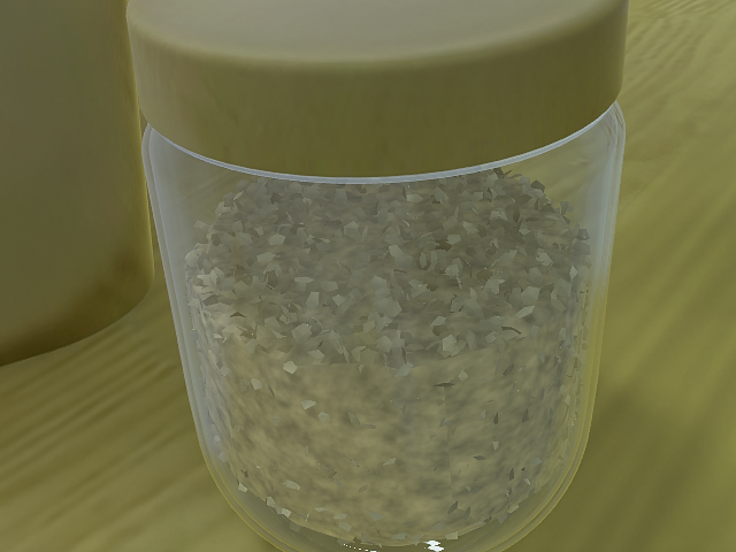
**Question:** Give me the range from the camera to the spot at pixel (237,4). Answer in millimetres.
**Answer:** 145 millimeters

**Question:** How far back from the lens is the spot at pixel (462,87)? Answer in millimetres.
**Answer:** 122 millimeters

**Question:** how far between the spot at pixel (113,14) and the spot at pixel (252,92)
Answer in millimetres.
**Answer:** 121 millimeters

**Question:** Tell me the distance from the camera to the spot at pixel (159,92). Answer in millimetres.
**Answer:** 137 millimeters

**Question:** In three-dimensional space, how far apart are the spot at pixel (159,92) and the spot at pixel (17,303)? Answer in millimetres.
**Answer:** 127 millimeters

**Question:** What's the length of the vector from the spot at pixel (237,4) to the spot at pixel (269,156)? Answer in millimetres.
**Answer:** 32 millimeters

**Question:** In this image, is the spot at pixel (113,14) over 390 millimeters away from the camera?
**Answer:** no

